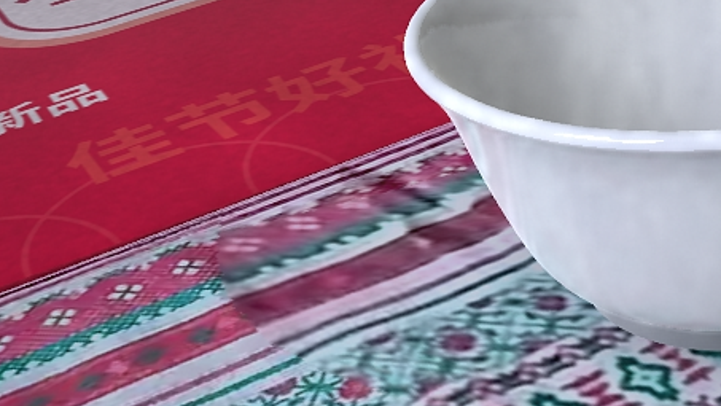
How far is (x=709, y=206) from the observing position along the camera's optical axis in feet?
0.699

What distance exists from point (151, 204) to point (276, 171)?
0.032 meters

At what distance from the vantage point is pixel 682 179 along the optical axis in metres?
0.209

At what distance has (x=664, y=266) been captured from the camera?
0.226 m

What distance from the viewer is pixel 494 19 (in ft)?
0.915

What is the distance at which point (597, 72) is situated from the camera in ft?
0.962

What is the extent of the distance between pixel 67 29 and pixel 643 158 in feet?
0.984

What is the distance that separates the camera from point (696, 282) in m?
0.227

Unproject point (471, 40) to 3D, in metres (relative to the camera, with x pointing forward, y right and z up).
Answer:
(0.272, 0.022, 0.032)

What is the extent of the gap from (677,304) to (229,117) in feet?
0.604

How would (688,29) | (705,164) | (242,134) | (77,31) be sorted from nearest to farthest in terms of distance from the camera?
1. (705,164)
2. (688,29)
3. (242,134)
4. (77,31)

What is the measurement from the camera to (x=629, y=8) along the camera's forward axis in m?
0.293

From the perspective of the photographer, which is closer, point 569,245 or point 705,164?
point 705,164

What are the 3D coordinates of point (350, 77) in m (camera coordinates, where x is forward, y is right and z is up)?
(0.403, -0.003, 0.036)

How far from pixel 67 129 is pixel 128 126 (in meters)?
0.018

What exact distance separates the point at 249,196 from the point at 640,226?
14.6 cm

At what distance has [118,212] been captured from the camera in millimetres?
348

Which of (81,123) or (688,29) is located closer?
(688,29)

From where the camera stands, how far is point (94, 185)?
0.363 meters

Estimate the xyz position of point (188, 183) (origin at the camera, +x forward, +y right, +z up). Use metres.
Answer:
(0.357, -0.043, 0.005)

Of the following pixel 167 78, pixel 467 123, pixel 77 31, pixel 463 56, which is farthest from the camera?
pixel 77 31

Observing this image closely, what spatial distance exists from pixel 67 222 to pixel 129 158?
0.110 feet

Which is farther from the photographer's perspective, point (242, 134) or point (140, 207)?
point (242, 134)
